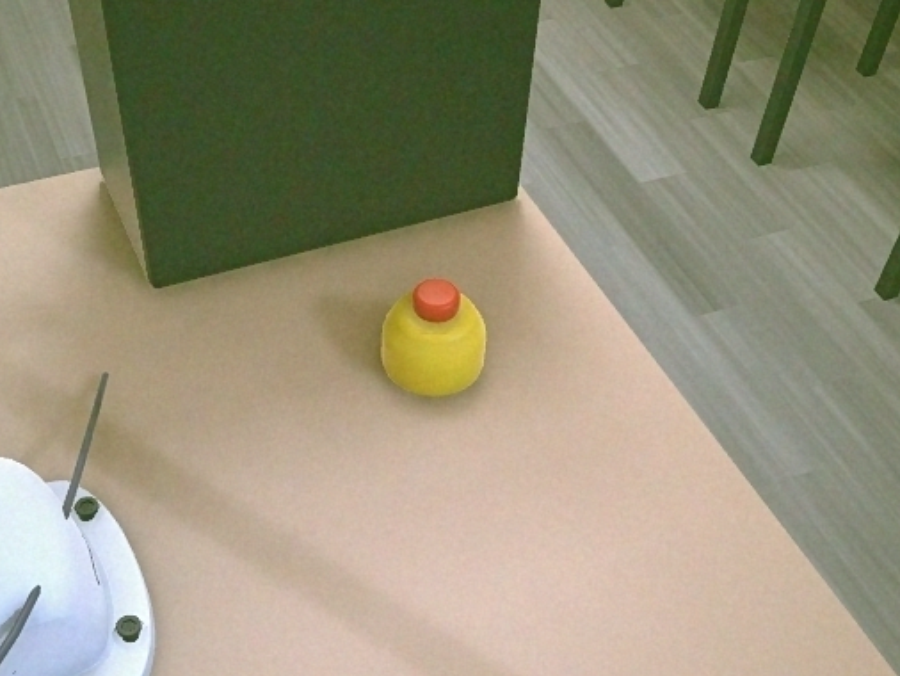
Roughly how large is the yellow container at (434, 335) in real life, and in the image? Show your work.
Real span ≈ 7.0 cm
Edge pixels: (433, 277), (433, 396)
Span in the image = 396 − 277 = 119 px
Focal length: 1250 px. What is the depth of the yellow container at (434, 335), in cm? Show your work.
Distance = focal length × real span / span in the image = 1250 × 7.0 / 119 = 73.5 cm
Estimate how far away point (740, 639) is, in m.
0.64
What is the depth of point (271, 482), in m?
0.69
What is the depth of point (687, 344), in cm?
191.3
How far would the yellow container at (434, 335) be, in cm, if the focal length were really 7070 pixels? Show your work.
Distance = focal length × real span / span in the image = 7070 × 7.0 / 119 = 415.9 cm
